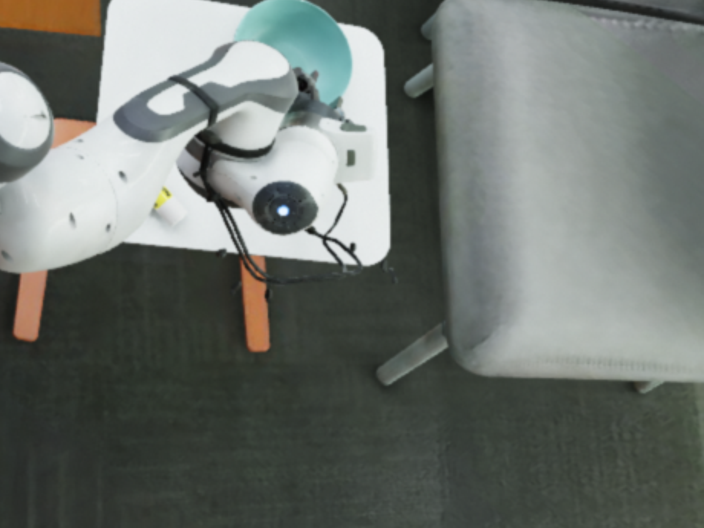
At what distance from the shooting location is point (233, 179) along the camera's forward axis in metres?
1.45

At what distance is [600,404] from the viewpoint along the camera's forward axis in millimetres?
2653

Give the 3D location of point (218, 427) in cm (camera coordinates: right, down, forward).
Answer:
(-23.5, 28.8, 235.7)

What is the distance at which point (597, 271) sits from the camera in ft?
7.19

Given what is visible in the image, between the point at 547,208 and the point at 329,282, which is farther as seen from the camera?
the point at 329,282

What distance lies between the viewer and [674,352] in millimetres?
2230

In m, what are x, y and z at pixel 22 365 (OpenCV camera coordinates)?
(-0.553, 0.169, 2.260)

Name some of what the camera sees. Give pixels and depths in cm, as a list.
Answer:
- grey lounge chair [563,114]: 223.6 cm

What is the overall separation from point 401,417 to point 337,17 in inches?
31.58

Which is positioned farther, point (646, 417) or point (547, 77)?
point (646, 417)

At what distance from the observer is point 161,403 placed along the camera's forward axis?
233.1 centimetres

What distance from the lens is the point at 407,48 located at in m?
2.68

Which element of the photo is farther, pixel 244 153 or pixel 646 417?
pixel 646 417

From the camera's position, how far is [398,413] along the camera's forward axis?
2.49 meters

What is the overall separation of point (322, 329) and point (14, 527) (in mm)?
641

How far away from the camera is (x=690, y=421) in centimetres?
272.2

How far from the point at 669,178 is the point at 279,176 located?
108.1cm

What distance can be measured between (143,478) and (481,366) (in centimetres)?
62.0
